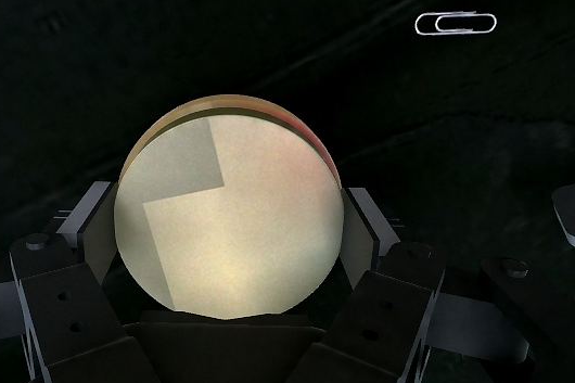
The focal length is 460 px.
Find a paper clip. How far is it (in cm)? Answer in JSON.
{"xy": [469, 29], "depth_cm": 16.2}
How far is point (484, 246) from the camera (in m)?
0.189
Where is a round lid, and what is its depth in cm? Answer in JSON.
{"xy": [255, 199], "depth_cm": 14.1}
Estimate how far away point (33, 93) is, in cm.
17.2
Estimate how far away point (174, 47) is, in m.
0.166
